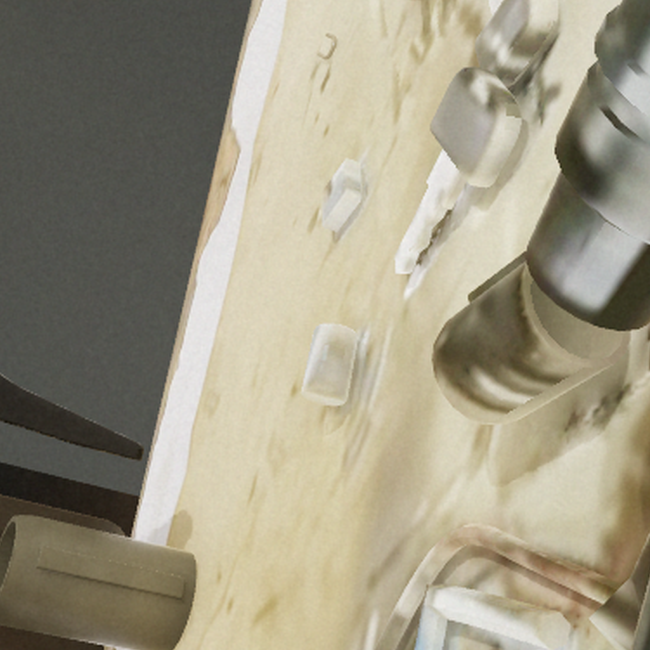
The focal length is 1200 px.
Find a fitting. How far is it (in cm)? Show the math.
Location: (148, 612)
Opposite edges: (78, 639), (103, 532)
Apparent span = sqrt((103 - 78)**2 + (639 - 532)**2) = 110 px
Physical span ~ 2.3 cm
Depth = focal length * physical span / apparent span = 1200 * 2.3 / 110 = 25.1 cm
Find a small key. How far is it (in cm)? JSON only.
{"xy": [481, 125], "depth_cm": 20.2}
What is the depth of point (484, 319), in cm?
15.8
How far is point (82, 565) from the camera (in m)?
0.26
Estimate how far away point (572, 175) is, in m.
0.11
